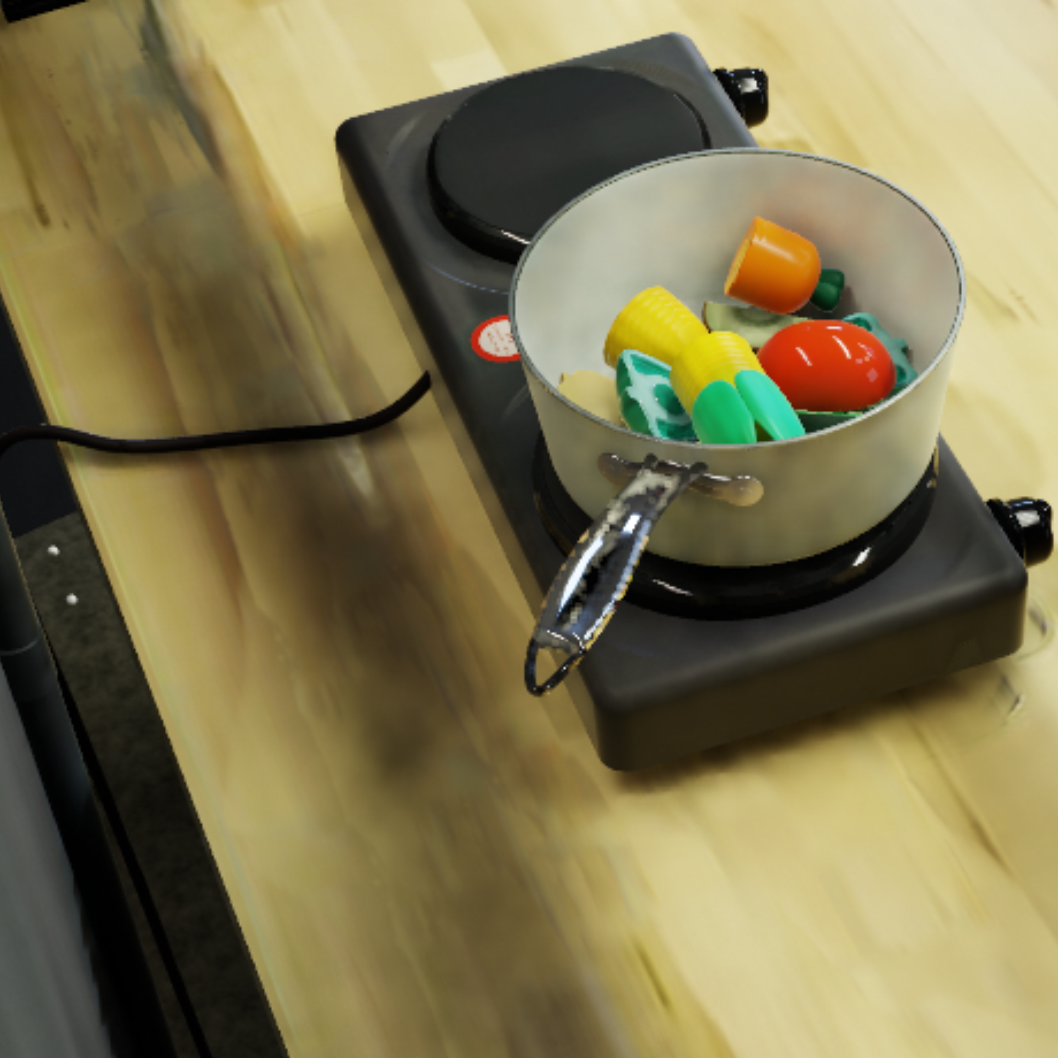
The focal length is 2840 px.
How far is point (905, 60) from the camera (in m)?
1.504
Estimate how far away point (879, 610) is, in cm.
115.6
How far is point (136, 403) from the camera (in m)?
1.371
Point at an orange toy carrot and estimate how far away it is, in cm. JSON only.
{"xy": [771, 281], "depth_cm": 120.5}
